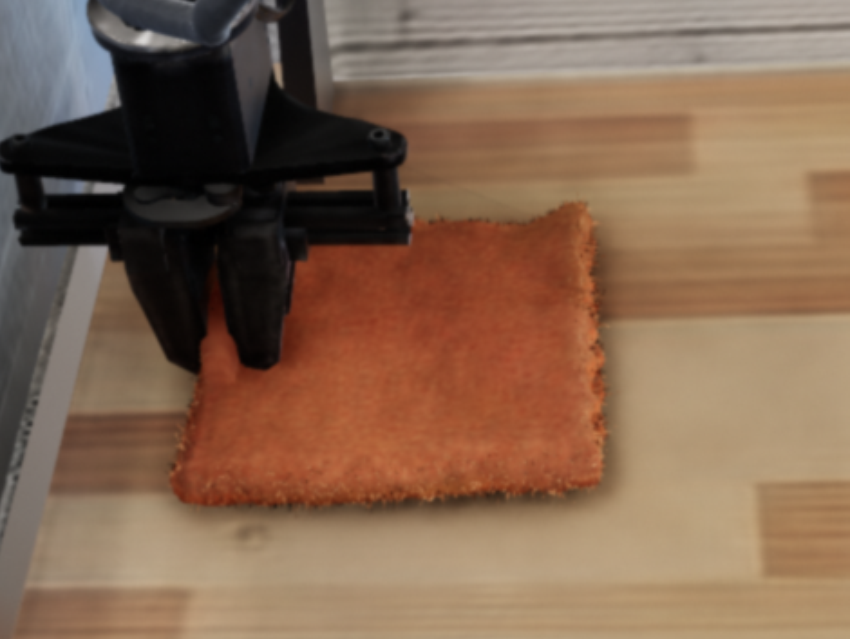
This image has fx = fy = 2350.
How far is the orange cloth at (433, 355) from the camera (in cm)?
59.5
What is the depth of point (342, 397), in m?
0.59
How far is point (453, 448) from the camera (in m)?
0.57
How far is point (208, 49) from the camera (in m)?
0.53
